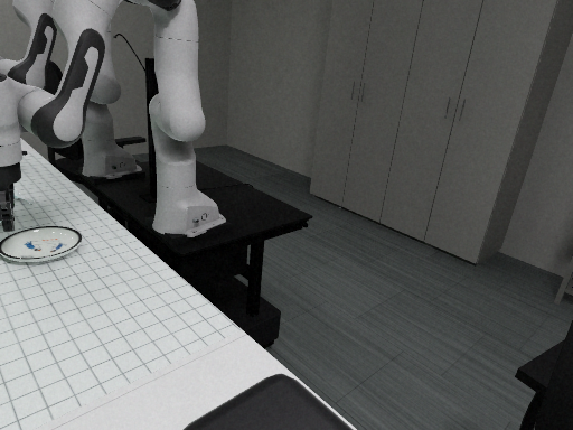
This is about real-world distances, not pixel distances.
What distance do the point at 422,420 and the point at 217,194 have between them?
1194mm

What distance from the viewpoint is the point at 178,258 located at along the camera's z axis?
3.889 feet

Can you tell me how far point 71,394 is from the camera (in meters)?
0.66

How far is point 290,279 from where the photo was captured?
2474 millimetres

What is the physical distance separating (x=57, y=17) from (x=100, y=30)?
0.272 ft

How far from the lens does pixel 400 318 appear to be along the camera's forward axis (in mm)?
2208

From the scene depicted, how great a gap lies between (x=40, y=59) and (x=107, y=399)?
3.284 feet

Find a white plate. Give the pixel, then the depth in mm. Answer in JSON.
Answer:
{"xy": [30, 239], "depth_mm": 1104}

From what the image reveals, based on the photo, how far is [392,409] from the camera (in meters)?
1.64

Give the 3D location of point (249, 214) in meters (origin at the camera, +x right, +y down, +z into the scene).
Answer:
(-0.132, -0.002, 1.437)

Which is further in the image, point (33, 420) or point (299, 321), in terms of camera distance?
point (299, 321)

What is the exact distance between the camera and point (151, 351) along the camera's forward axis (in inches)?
30.26

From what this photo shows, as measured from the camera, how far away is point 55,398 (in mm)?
653

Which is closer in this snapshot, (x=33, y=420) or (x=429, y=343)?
(x=33, y=420)

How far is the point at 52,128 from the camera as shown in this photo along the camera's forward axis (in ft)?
2.72

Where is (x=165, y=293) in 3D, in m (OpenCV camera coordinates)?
(-0.280, 0.182, 0.941)

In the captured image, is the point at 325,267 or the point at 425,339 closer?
the point at 425,339

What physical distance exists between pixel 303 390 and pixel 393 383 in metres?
1.86
